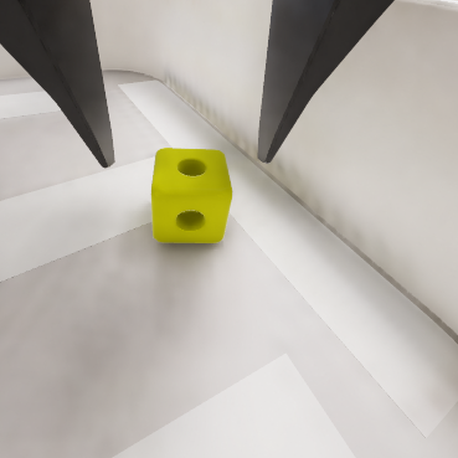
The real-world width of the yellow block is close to 0.03 meters.
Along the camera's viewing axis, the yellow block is 0.11 meters out.
